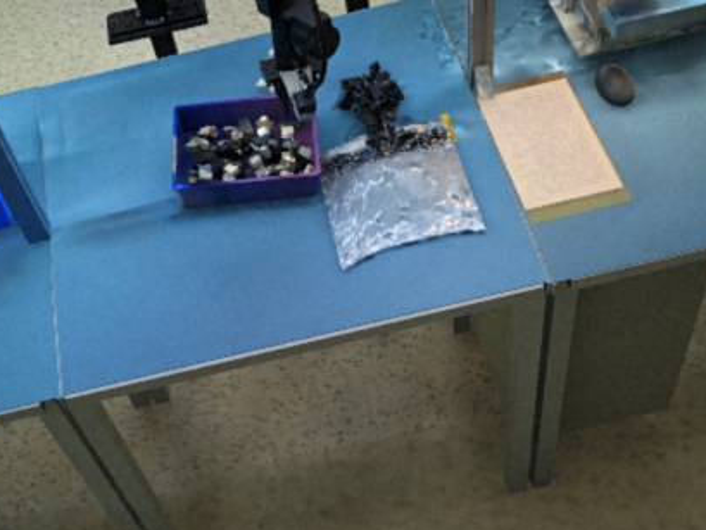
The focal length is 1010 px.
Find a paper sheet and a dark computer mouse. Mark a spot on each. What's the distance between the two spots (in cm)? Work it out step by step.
Paper sheet: pixel (544, 135), depth ≈ 174.2 cm
Dark computer mouse: pixel (622, 94), depth ≈ 174.3 cm
Offset across the image ≈ 15.3 cm
Depth offset = 174.3 − 174.2 = 0.1 cm
Distance = √(offset across the image² + depth offset²) = √(15.3² + 0.1²) = 15.3 cm
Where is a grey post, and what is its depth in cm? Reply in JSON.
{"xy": [482, 11], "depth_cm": 170.3}
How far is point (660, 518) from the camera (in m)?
2.126
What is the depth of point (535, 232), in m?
1.624
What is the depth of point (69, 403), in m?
1.584
